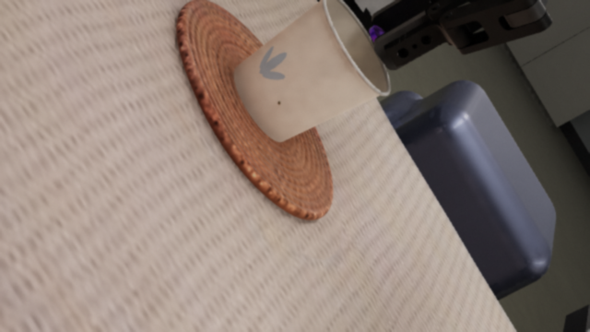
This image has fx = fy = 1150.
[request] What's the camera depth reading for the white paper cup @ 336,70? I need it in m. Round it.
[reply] About 0.67m
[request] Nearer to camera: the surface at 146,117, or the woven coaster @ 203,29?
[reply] The surface at 146,117
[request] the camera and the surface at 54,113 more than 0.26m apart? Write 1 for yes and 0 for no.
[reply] 1
